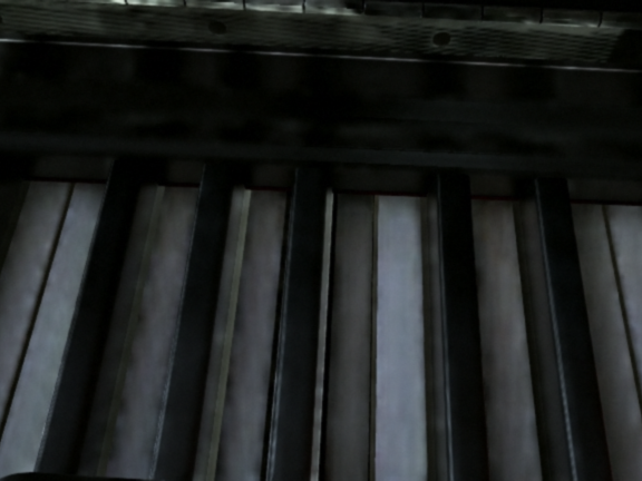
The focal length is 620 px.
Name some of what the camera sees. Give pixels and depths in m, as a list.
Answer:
- white piano key (358,246): 0.187 m

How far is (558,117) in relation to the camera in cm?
16.6

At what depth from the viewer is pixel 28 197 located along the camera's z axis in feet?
0.626

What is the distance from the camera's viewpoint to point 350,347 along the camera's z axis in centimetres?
17.3

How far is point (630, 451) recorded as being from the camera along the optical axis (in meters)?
0.153

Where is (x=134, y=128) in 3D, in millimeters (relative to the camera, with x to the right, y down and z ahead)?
(-52, -31, 175)

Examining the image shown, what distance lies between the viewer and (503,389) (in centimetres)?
16.1

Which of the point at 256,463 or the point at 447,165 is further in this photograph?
the point at 447,165

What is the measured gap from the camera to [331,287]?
8.44 inches

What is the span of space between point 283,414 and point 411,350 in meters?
0.041

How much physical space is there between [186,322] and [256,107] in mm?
60

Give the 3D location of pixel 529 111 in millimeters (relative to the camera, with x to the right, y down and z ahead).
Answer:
(57, -35, 166)

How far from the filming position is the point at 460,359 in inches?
5.97

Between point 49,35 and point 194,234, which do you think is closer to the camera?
point 49,35

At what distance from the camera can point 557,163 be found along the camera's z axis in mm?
174
